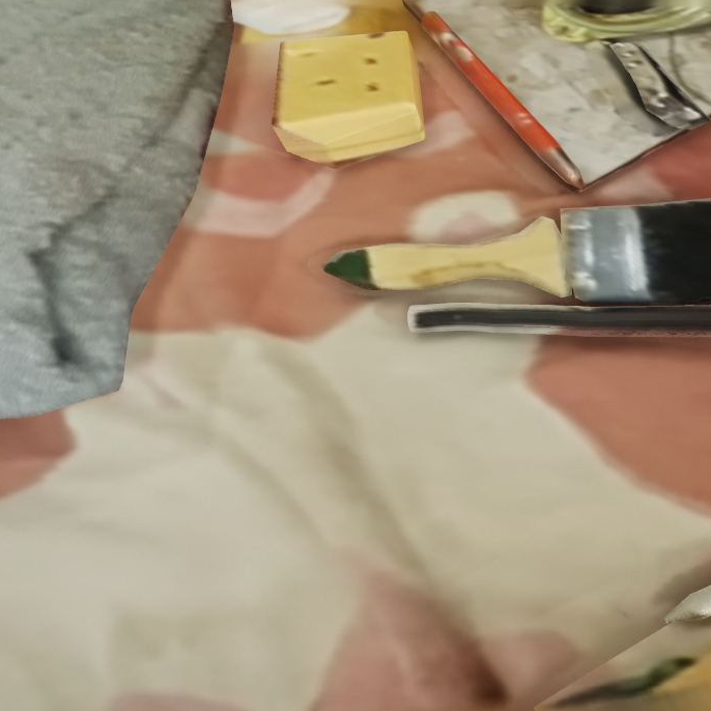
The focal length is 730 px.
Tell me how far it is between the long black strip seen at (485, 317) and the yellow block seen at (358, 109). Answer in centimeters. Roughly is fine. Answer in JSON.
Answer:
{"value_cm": 14}
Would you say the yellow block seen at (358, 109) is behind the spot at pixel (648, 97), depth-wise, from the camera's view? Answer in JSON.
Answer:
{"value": true}
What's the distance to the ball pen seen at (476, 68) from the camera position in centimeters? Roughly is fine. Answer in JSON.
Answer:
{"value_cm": 37}
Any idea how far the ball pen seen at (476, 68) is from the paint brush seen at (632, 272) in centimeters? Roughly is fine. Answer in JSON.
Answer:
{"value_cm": 15}
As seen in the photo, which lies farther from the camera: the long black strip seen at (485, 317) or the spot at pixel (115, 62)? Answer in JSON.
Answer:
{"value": "spot at pixel (115, 62)"}
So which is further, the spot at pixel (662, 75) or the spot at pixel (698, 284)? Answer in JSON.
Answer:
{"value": "spot at pixel (662, 75)"}
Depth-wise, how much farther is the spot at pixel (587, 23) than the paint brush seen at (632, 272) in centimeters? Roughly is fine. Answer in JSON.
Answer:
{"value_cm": 9}
